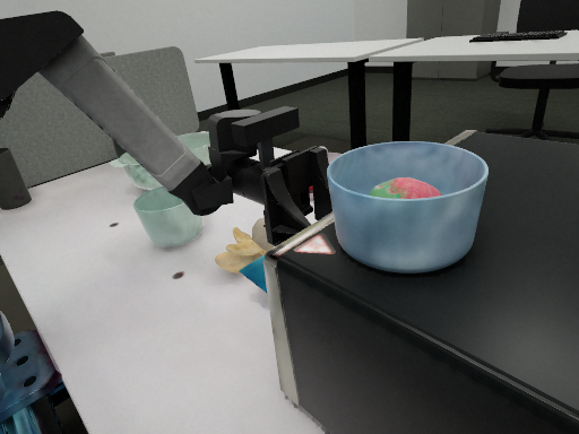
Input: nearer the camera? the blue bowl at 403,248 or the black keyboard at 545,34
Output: the blue bowl
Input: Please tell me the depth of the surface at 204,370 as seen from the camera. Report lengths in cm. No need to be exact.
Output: approximately 46 centimeters
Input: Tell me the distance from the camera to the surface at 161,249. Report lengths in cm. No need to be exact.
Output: approximately 73 centimeters
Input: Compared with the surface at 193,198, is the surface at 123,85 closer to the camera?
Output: yep
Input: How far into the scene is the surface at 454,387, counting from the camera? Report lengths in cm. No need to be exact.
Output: approximately 21 centimeters
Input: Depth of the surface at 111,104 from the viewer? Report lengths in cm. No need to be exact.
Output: approximately 40 centimeters
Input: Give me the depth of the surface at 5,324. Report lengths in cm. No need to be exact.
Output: approximately 45 centimeters
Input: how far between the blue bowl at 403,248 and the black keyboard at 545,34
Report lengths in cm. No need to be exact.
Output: approximately 183 centimeters
